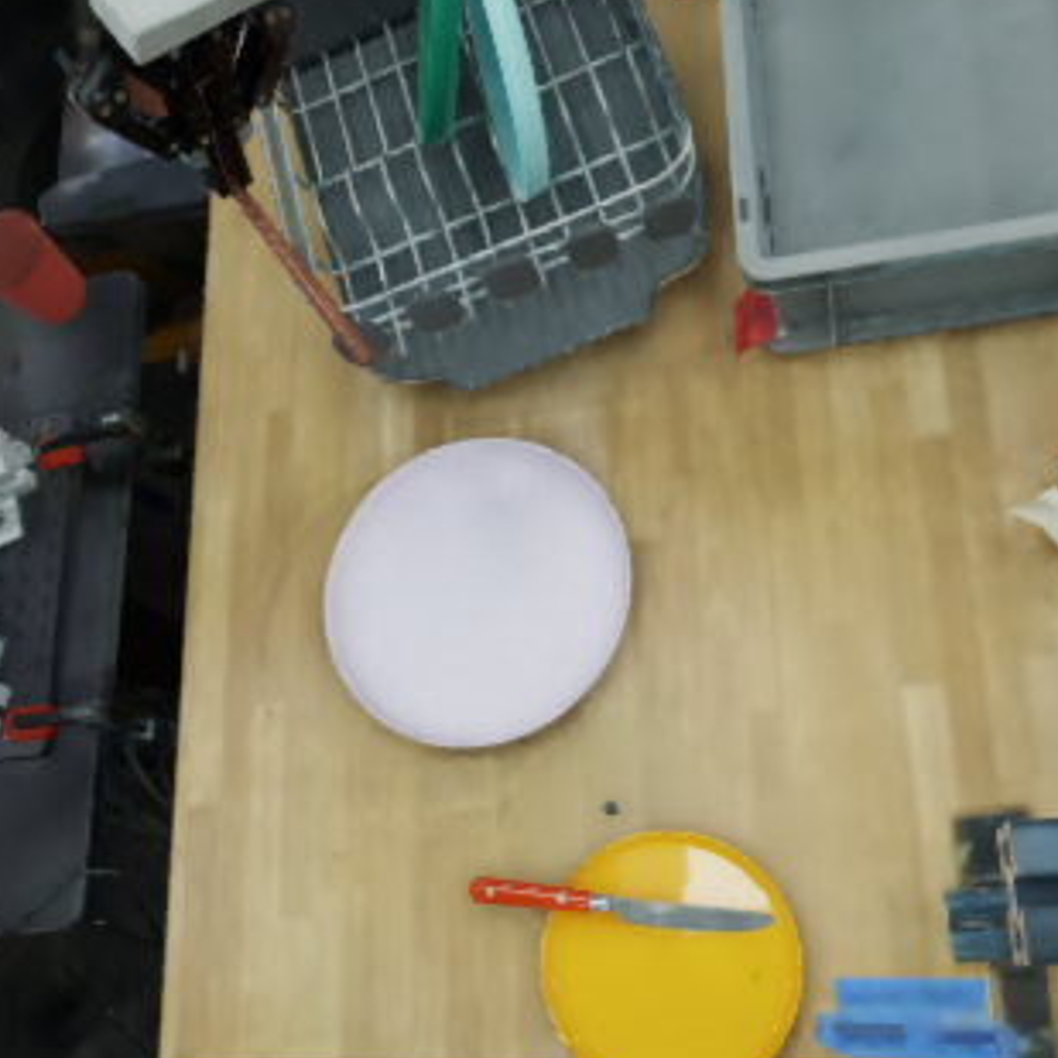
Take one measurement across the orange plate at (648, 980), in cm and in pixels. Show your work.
Physical span ~ 17.7 cm
Opposite edges: (541, 968), (801, 968)
Span in the image = 801 - 541 = 260 px
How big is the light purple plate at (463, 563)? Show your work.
Physical span ~ 24.4 cm
Opposite edges: (477, 438), (477, 745)
Span in the image = 745 - 438 = 307 px
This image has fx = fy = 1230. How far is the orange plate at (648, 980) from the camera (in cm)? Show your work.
Distance = focal length * physical span / span in the image = 1230 * 17.7 / 260 = 83.7 cm
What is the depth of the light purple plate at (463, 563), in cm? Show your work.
Distance = focal length * physical span / span in the image = 1230 * 24.4 / 307 = 97.8 cm
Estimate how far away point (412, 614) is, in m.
0.96
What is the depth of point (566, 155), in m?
1.01
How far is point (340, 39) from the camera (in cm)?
106.3
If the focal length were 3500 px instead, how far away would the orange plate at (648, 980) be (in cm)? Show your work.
Distance = focal length * physical span / span in the image = 3500 * 17.7 / 260 = 238.3 cm
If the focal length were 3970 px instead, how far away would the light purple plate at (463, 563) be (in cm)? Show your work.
Distance = focal length * physical span / span in the image = 3970 * 24.4 / 307 = 315.5 cm
